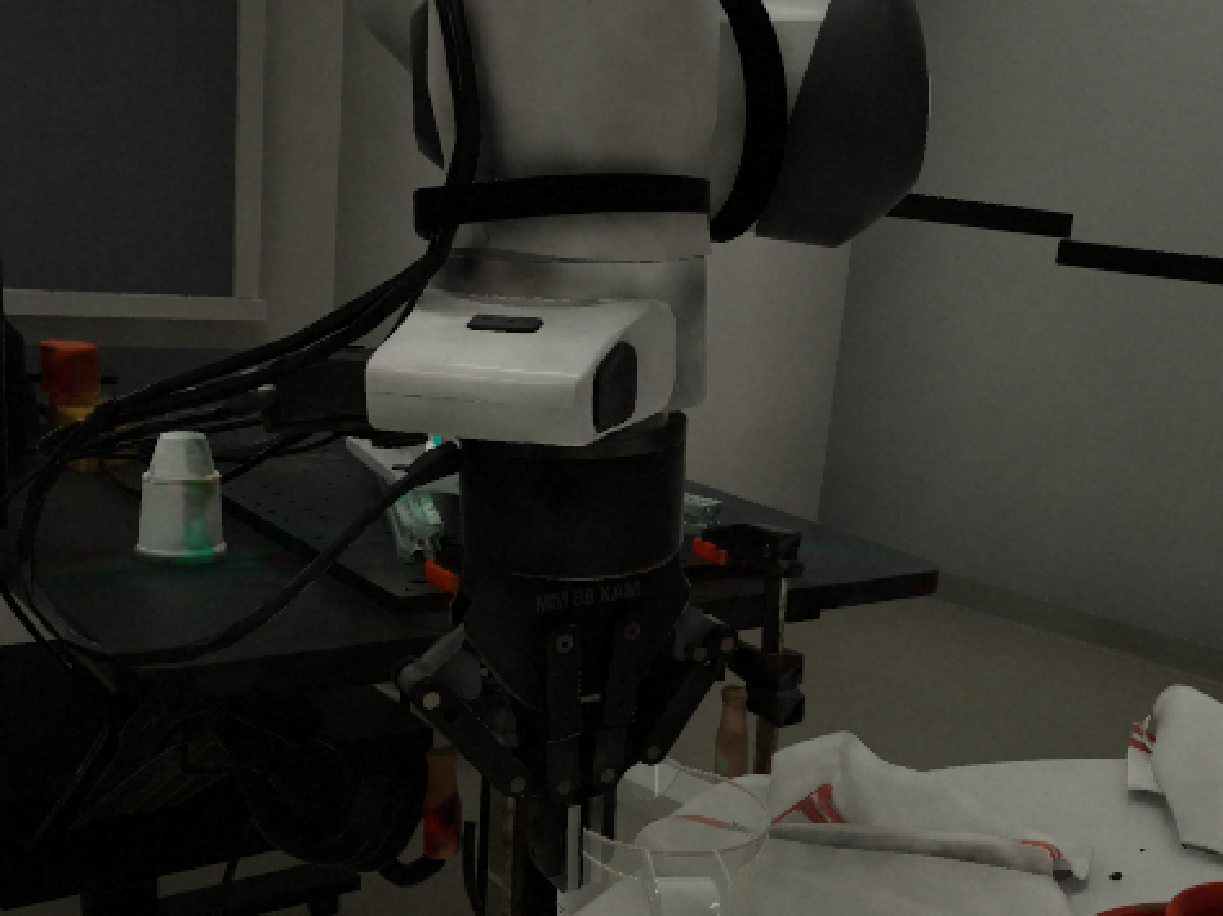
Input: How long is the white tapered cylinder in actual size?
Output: 8.2 cm.
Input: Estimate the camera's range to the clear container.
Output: 49.2 cm.
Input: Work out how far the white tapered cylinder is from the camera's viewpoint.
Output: 84.3 cm.
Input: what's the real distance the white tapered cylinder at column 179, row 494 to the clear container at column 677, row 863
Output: 50.6 cm.
